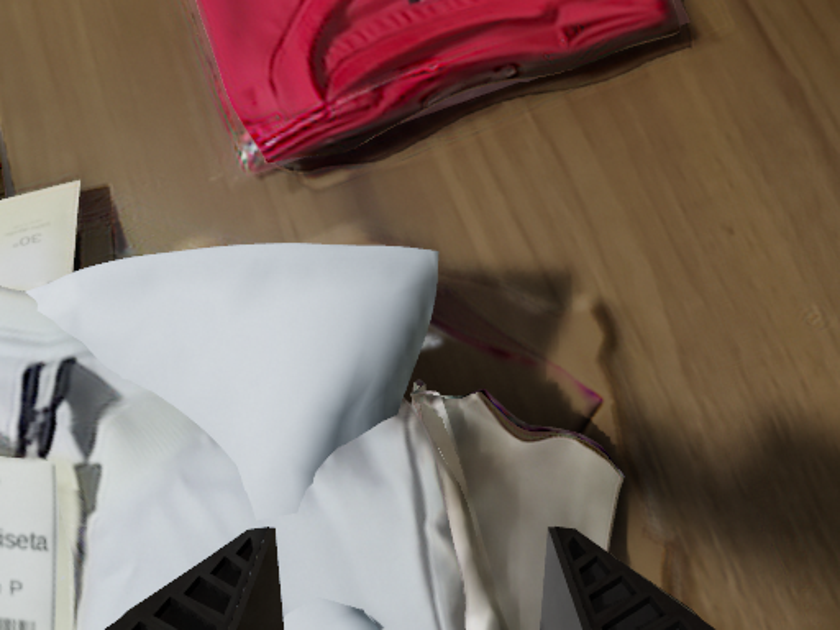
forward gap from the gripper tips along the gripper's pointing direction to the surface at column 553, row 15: 7.1 inches.
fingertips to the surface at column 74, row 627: 4.0 inches to the left, 2.6 inches down and 2.3 inches forward.
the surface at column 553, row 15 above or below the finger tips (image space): Above.
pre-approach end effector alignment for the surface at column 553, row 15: 2.2 inches to the right and 4.7 inches up.
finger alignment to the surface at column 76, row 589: 4.0 inches to the left and 2.2 inches down.
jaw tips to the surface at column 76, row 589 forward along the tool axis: 2.4 inches.
